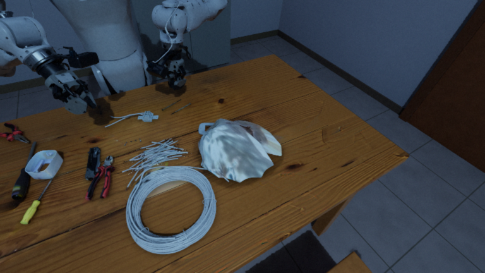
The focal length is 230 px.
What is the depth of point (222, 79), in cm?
116.1
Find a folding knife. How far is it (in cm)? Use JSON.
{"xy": [90, 171], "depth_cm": 73.8}
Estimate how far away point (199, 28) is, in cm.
224.5
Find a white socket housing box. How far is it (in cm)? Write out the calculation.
Pixel: (43, 158)
Opposite edges: (34, 155), (56, 174)
Span in the image = sqrt((56 - 34)^2 + (174 - 155)^2) = 29 px
Real span: about 9.1 cm
Depth = focal length * real span / span in the image = 230 * 9.1 / 29 = 72.2 cm
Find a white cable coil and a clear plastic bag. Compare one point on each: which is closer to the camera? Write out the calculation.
White cable coil: at (146, 243), depth: about 58.2 cm
Clear plastic bag: at (240, 158), depth: about 77.0 cm
Compare the depths: 58.2 < 77.0
Closer: white cable coil
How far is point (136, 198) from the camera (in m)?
0.66
